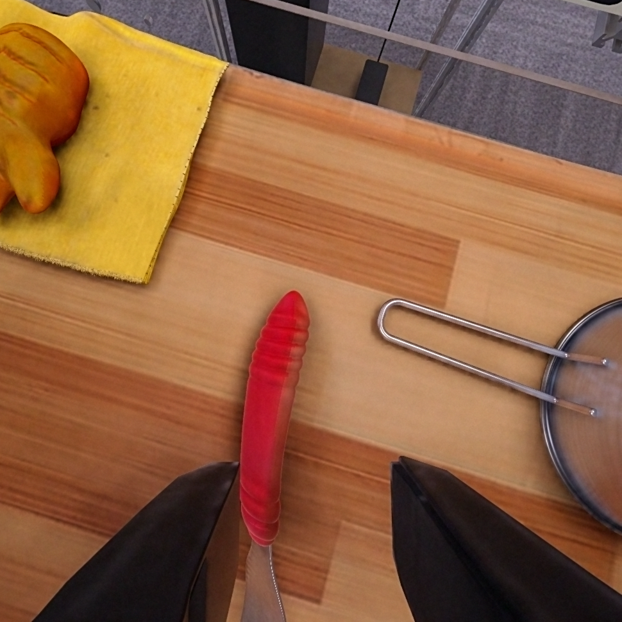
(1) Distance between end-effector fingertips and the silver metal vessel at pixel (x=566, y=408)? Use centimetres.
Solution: roughly 10.6 cm
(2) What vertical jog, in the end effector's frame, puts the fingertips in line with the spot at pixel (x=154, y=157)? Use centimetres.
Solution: 10.7 cm up
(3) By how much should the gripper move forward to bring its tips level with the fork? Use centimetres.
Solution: roughly 2.1 cm
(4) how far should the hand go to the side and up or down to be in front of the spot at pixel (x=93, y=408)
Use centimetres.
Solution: 8.3 cm to the left and 0.6 cm up
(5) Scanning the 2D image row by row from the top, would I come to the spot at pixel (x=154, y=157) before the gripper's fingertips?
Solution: yes
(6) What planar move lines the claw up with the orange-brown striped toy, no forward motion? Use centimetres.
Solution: 9.6 cm to the left and 11.4 cm up
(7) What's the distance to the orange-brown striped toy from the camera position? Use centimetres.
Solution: roughly 8.5 cm
